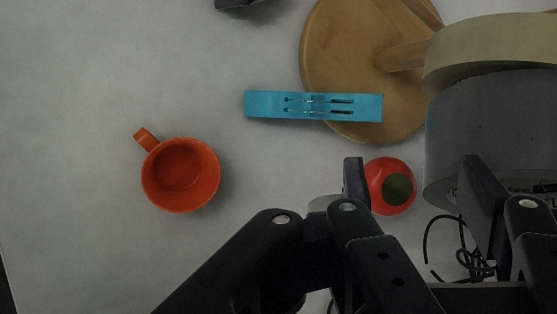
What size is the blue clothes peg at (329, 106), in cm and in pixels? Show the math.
True span ≈ 12.0 cm
Edges: (243, 103), (382, 108)
Apparent span = √((382 - 243)² + (108 - 103)²) = 139 px
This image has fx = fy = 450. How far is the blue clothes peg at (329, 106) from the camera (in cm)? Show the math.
Depth = focal length × true span / apparent span = 450 × 12.0 / 139 = 38.8 cm
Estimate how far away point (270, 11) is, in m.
0.406
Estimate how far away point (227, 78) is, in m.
0.394
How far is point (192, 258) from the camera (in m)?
0.391
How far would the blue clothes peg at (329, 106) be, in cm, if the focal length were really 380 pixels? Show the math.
Depth = focal length × true span / apparent span = 380 × 12.0 / 139 = 32.8 cm
